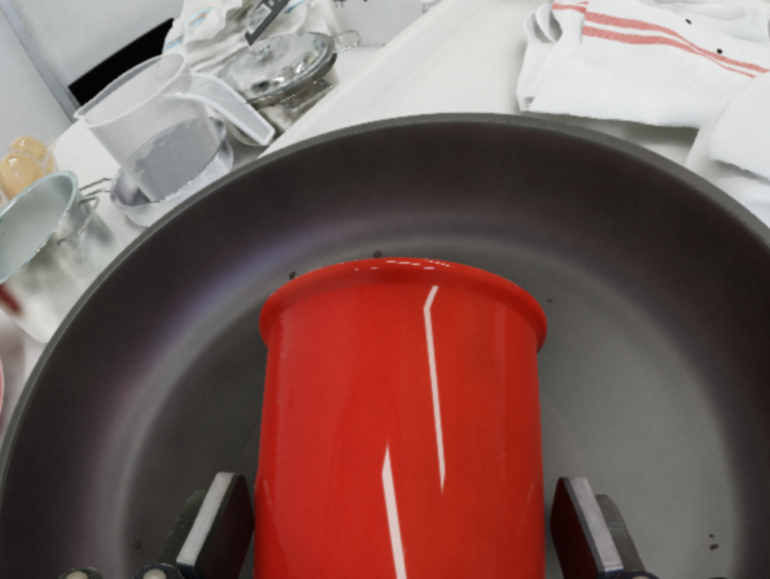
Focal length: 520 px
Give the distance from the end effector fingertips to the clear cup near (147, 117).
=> 25.0 cm
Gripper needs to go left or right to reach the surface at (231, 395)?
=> left
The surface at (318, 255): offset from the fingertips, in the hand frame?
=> left 4.4 cm, up 3.3 cm, forward 12.3 cm
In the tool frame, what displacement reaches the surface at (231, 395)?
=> left 7.8 cm, down 1.6 cm, forward 7.0 cm
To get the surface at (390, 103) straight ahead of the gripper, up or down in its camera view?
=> up
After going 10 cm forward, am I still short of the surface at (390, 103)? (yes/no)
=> yes
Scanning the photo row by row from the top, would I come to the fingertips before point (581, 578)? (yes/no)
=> yes
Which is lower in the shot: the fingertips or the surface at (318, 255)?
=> the fingertips
